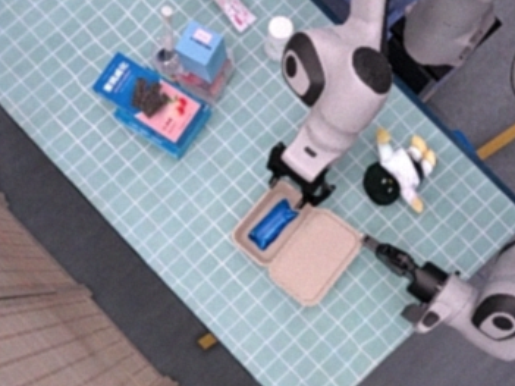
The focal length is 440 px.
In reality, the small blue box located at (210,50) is 10 cm wide.
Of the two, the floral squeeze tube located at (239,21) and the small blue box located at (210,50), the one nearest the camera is the small blue box.
